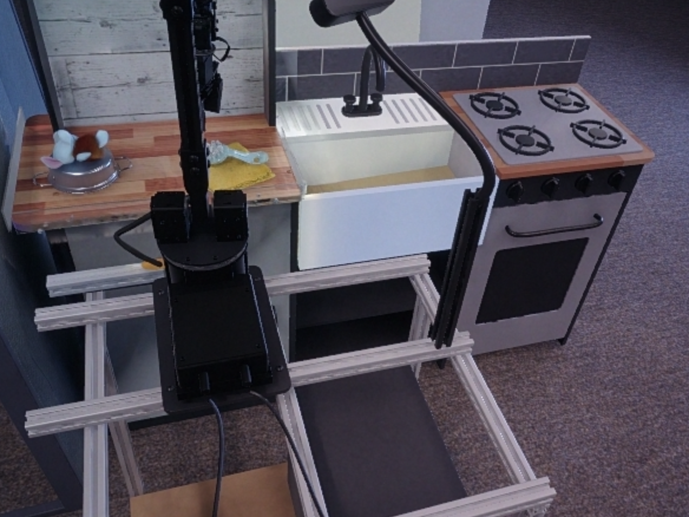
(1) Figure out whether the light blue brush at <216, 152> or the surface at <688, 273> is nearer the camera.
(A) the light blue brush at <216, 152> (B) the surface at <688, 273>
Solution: (A) the light blue brush at <216, 152>
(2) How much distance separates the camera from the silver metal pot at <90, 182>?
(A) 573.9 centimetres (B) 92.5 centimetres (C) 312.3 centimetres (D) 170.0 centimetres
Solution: (B) 92.5 centimetres
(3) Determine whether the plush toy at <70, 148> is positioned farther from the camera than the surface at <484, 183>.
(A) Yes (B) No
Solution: (A) Yes
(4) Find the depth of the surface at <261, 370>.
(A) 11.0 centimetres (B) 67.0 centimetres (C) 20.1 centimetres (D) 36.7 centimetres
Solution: (B) 67.0 centimetres
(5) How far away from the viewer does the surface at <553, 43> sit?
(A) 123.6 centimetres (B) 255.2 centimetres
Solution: (A) 123.6 centimetres
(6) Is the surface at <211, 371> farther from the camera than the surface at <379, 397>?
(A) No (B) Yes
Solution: (A) No
